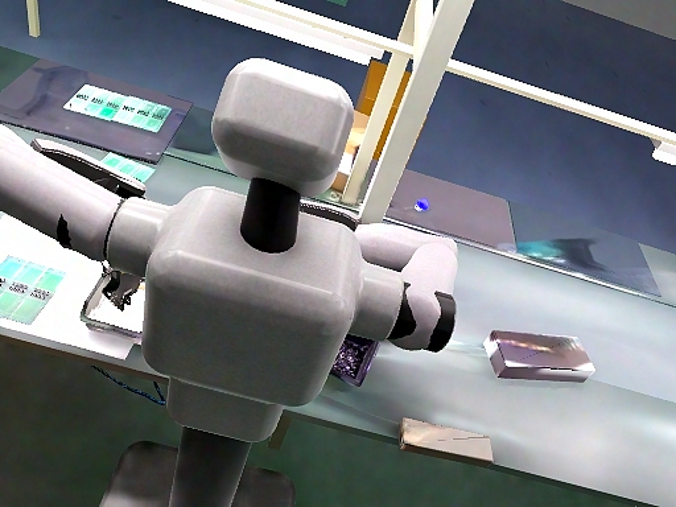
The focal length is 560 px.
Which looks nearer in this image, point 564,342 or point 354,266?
point 354,266

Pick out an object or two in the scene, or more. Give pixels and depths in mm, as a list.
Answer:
- flat rectangular sheet (81, 102): 1705 mm
- shiny rectangular block (565, 362): 1405 mm
- green circuit board (12, 280): 1192 mm
- beige rectangular block (457, 442): 1180 mm

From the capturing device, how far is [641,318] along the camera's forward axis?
67.76 inches

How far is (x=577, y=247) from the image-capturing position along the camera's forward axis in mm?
1890

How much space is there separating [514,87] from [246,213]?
68.5cm

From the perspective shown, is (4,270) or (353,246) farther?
(4,270)

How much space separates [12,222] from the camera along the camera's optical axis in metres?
1.31

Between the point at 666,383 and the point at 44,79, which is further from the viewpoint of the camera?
the point at 44,79

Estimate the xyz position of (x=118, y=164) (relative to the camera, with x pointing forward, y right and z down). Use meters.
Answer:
(1.564, -0.611, -0.248)

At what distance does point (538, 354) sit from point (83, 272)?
1.10 m

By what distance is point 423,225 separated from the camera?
174.1 centimetres

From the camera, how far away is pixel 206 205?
2.366 feet

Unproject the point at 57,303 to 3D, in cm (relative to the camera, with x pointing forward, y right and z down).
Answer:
(118.9, -59.3, 10.5)

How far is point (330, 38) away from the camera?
1.09m

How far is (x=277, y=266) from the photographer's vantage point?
0.68m

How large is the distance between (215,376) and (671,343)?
1484 millimetres

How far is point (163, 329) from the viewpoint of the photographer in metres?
0.69

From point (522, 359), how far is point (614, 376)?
12.90 inches
